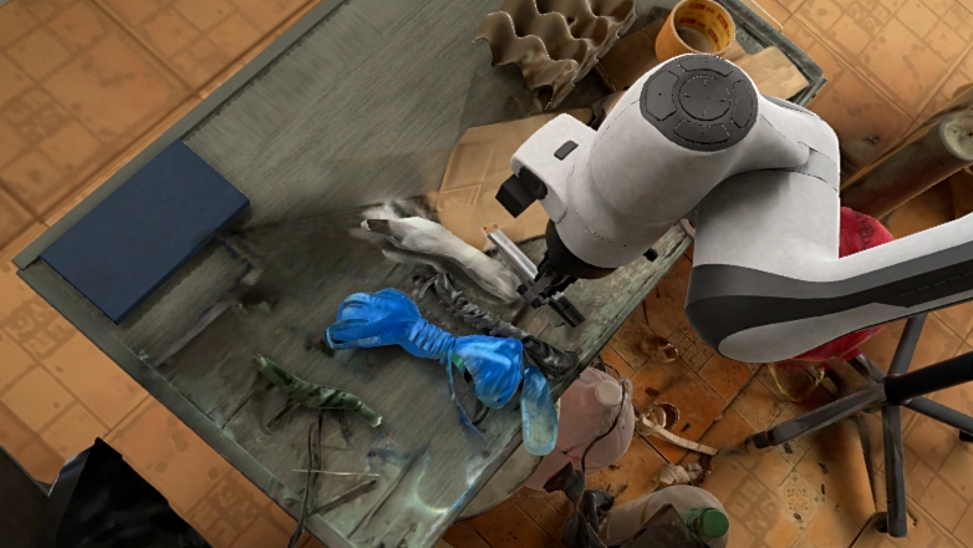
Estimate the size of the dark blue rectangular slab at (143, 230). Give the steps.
Physical size ~ 17.9 cm
Endpoints: (77, 291), (212, 168)
Apparent size = sqrt((212 - 77)**2 + (291 - 168)**2) = 183 px
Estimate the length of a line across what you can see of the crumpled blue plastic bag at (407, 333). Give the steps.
Physical size ~ 19.2 cm
Endpoints: (347, 296), (511, 397)
Apparent size = sqrt((511 - 347)**2 + (397 - 296)**2) = 193 px
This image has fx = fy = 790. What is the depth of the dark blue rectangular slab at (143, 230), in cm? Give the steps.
Depth = focal length * physical size / apparent size = 790 * 17.9 / 183 = 77.3 cm
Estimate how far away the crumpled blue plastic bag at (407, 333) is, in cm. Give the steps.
Depth = focal length * physical size / apparent size = 790 * 19.2 / 193 = 78.6 cm
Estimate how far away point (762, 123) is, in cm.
49.1
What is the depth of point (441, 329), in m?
0.78
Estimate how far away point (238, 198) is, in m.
0.79
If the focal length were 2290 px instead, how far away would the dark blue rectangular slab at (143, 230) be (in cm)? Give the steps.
Depth = focal length * physical size / apparent size = 2290 * 17.9 / 183 = 224.0 cm
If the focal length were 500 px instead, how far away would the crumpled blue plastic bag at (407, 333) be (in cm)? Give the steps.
Depth = focal length * physical size / apparent size = 500 * 19.2 / 193 = 49.7 cm
